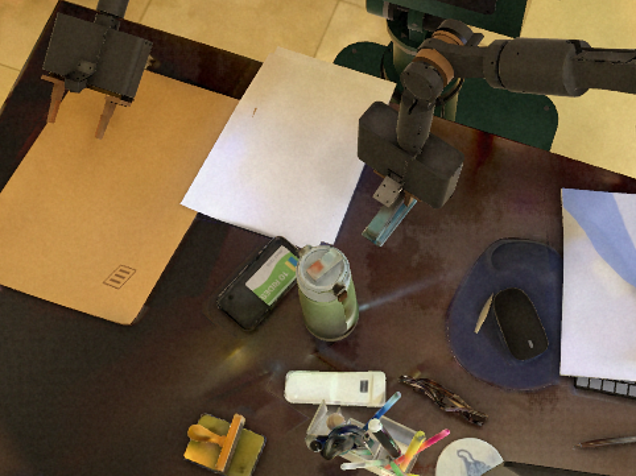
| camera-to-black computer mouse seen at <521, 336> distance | 157cm |
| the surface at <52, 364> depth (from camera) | 163cm |
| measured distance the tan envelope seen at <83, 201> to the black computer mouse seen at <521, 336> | 71cm |
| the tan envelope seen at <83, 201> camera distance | 171cm |
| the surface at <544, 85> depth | 114cm |
